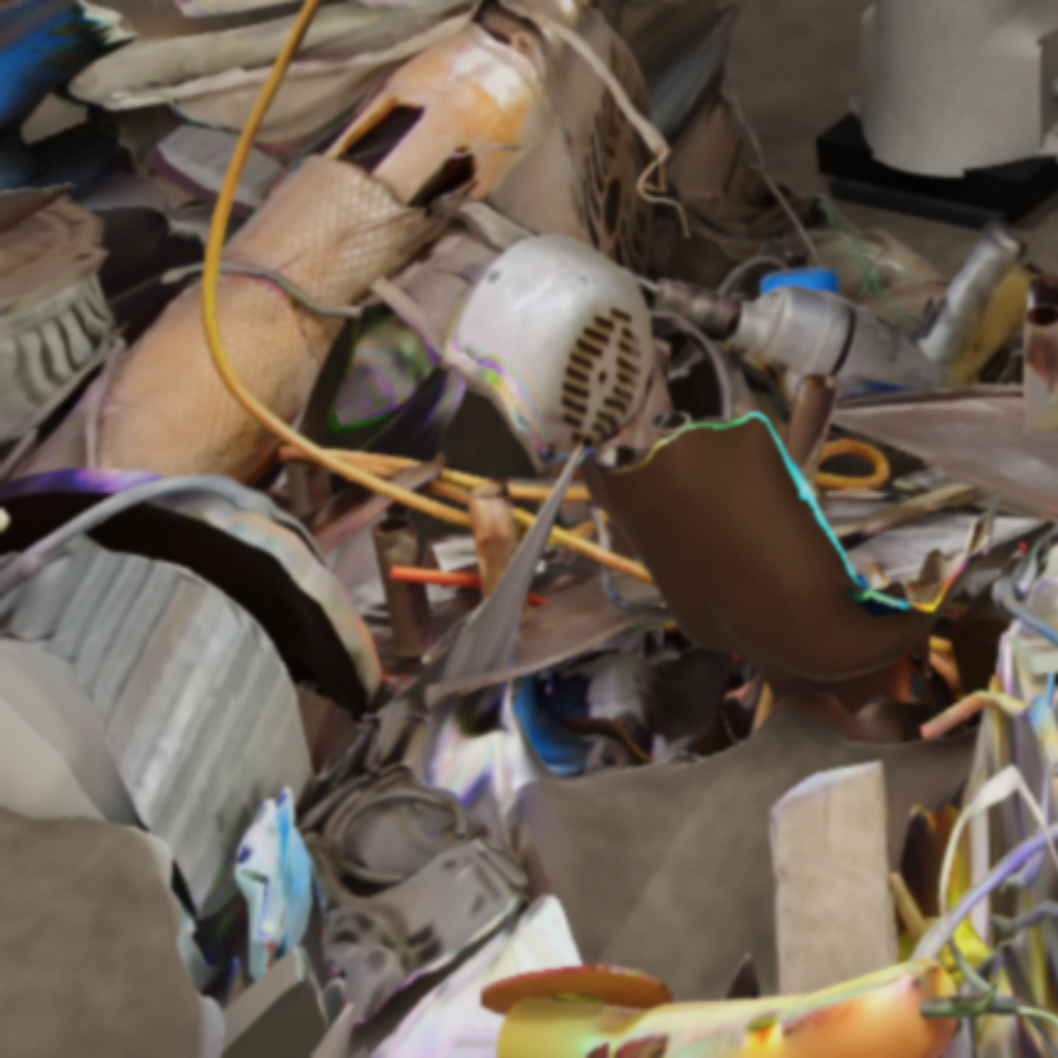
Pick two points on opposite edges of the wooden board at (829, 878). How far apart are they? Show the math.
Real size ≈ 6.4 cm
Endpoints: (774, 881), (890, 876)
Size in pixels = sqrt((890 - 774)^2 + (881 - 876)^2) = 116 px
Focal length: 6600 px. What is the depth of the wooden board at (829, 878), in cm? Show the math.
Depth = focal length * real size / size in pixels = 6600 * 6.4 / 116 = 364.1 cm
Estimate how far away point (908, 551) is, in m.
3.97
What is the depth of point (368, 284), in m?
4.09
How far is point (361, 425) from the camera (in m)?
4.05
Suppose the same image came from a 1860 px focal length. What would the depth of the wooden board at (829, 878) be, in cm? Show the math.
Depth = focal length * real size / size in pixels = 1860 * 6.4 / 116 = 102.6 cm
